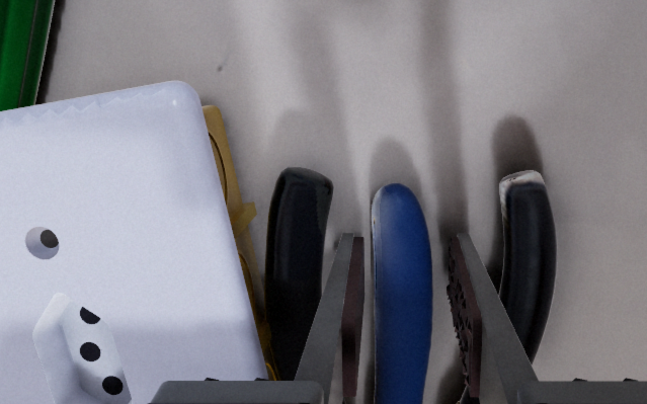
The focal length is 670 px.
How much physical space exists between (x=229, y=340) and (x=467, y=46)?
99mm

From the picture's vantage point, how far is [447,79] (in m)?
0.184

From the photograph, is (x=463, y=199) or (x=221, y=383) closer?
(x=221, y=383)

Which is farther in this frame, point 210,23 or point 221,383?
point 210,23

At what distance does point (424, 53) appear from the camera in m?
0.183

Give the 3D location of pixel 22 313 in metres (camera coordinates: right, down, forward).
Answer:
(-0.067, 0.025, 0.159)

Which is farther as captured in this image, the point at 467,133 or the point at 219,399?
the point at 467,133

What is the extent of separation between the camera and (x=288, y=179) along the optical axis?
0.608 ft

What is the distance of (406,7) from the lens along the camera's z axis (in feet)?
0.591

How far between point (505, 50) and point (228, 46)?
0.255 feet

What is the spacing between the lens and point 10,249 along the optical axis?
15.5 centimetres

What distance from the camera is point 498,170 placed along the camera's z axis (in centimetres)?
18.9

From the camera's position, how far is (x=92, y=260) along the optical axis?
0.499ft

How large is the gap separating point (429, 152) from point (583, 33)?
0.053 m

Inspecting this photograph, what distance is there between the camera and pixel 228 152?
0.196 metres

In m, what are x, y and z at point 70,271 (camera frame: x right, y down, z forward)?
(-0.055, 0.015, 0.154)

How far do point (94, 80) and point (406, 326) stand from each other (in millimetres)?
115
